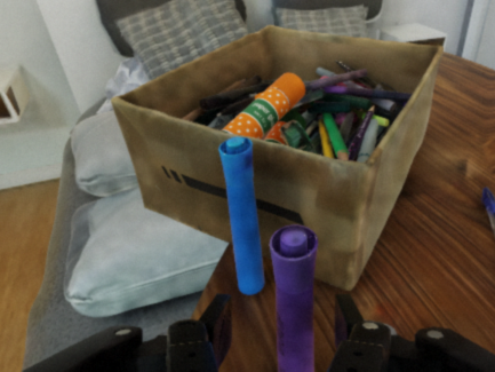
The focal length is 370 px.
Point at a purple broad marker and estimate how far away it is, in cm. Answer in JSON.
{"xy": [288, 329], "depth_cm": 16.1}
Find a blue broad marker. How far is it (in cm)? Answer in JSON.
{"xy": [244, 213], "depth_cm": 21.6}
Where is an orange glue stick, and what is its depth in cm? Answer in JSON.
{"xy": [257, 116], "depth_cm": 29.5}
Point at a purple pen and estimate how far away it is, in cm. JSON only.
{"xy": [406, 96], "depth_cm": 36.6}
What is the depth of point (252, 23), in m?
1.960
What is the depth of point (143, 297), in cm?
71.1
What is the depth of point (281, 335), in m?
0.167
